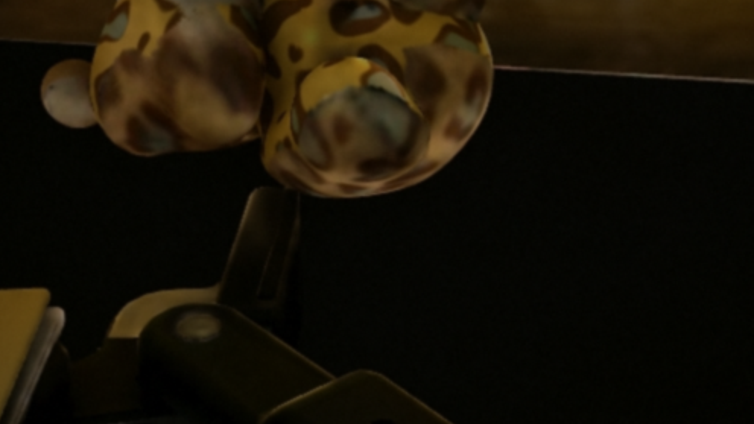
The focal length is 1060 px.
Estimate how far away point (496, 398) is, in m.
0.205
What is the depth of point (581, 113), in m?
0.225
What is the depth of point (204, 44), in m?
0.147
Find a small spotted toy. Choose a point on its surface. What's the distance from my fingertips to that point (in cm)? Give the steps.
Where the fingertips would meet: at (577, 209), depth ~ 17.1 cm
Small spotted toy: at (307, 53), depth ~ 14.7 cm
Forward = object depth - fingertip depth = 14.7 - 17.1 = -2.4 cm
Right of the fingertips ~ -4.1 cm
Down from the fingertips ~ -2.5 cm
Total distance = sqrt(forward**2 + right**2 + down**2) = sqrt((-2.4)**2 + (-4.1)**2 + (-2.5)**2) = 5.4 cm
